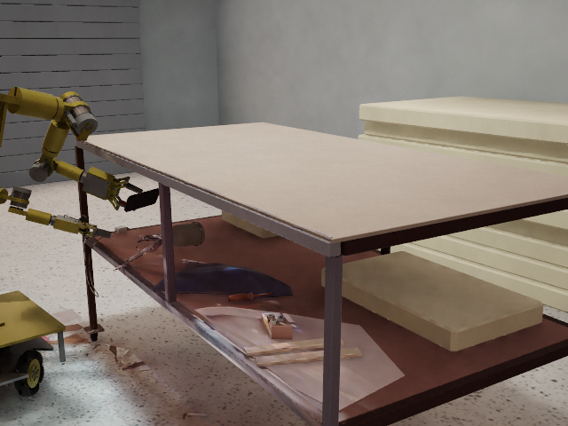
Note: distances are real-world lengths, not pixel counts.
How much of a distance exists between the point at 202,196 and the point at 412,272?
0.782 meters

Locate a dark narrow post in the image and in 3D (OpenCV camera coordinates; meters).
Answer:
[333, 326], at (0.097, 0.223, 1.320)

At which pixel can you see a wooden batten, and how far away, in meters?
(279, 347), 1.736 meters

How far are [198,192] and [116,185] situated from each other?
0.783m

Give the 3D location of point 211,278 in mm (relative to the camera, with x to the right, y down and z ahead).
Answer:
(-242, 218, 2243)

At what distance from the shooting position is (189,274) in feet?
7.551

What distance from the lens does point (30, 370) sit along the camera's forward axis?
244.5 cm

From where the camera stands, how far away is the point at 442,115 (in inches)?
144.35

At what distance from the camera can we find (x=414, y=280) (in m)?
2.078

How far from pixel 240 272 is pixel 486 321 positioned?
2.783ft

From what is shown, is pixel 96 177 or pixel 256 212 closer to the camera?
pixel 256 212

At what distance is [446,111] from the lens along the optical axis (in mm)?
3694

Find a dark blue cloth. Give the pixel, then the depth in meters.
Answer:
(206, 272), 2.288 meters

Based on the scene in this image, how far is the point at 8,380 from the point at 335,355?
4.807 feet

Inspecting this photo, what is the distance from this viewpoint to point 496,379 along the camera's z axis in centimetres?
162.6

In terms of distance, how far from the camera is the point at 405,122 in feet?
12.775

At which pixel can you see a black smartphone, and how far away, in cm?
[135, 202], 245.6 cm

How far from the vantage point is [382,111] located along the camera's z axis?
4029mm

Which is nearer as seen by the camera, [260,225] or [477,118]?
[260,225]

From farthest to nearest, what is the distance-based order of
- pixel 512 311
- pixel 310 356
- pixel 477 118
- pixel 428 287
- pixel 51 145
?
1. pixel 477 118
2. pixel 51 145
3. pixel 428 287
4. pixel 512 311
5. pixel 310 356

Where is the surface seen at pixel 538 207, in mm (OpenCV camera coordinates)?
(598, -14, 1578)
